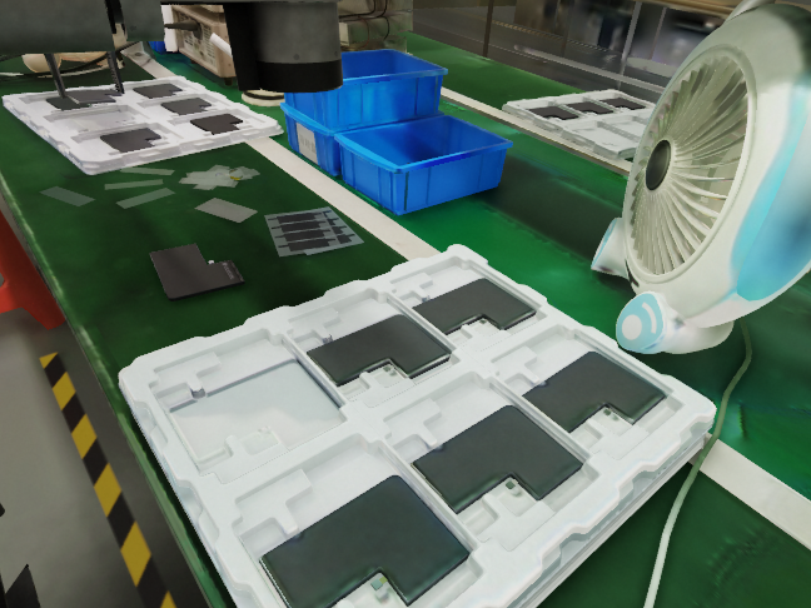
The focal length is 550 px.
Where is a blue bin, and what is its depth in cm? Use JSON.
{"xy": [387, 98], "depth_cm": 73.2}
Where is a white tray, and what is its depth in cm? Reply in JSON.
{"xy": [260, 423], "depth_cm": 35.8}
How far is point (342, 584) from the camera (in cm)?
27.5
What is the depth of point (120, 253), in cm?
54.6
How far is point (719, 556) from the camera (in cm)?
33.9
